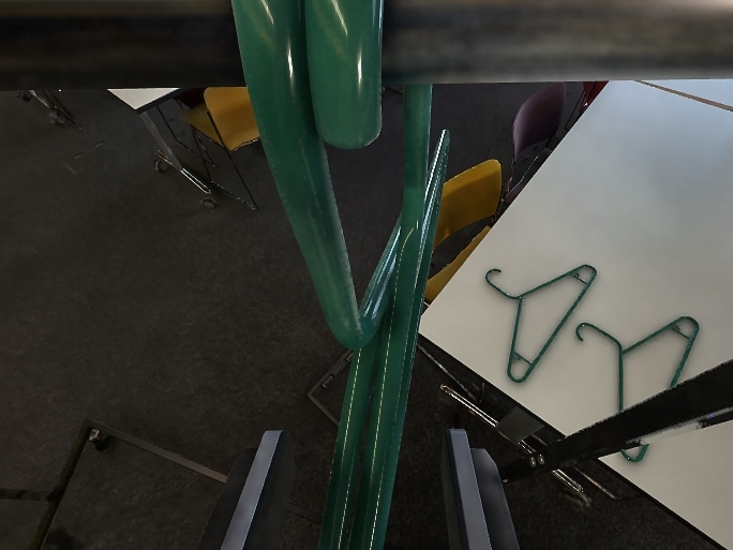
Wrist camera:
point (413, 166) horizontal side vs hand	Right
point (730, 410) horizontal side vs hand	Right
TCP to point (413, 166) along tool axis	3.4 centimeters
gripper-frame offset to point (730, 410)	20.7 centimeters to the right, 7.7 centimeters down and 7.6 centimeters forward
